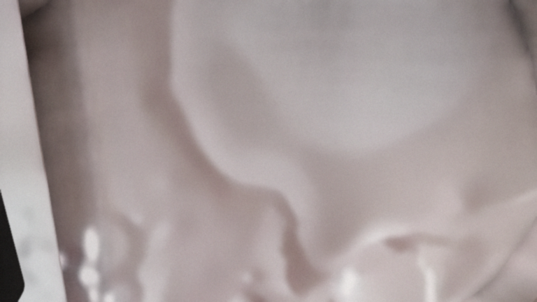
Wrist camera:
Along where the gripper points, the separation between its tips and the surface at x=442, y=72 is 116 mm.
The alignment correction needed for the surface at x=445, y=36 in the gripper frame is 55 mm to the right and 16 mm down.
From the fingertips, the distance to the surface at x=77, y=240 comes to 134 mm.
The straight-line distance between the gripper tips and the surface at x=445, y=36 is 132 mm.
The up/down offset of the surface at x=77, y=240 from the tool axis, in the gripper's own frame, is 76 mm down.
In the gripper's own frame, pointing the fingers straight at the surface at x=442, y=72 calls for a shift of 55 mm to the right and 27 mm down.
